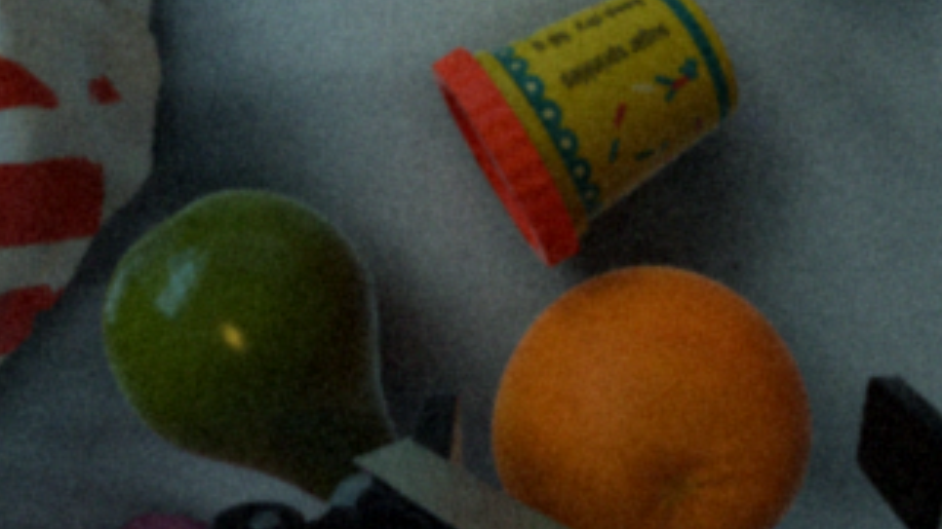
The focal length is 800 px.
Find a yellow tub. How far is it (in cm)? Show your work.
Pixel: (656, 74)
Endpoints: (577, 11), (665, 166)
Apparent size = √((665 − 577)² + (166 − 11)²) = 178 px
Actual size ≈ 3.9 cm
Distance from the camera = focal length × actual size / apparent size = 800 × 3.9 / 178 = 17.5 cm
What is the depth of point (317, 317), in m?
0.159
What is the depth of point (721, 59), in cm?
16.3
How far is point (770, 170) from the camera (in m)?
0.205
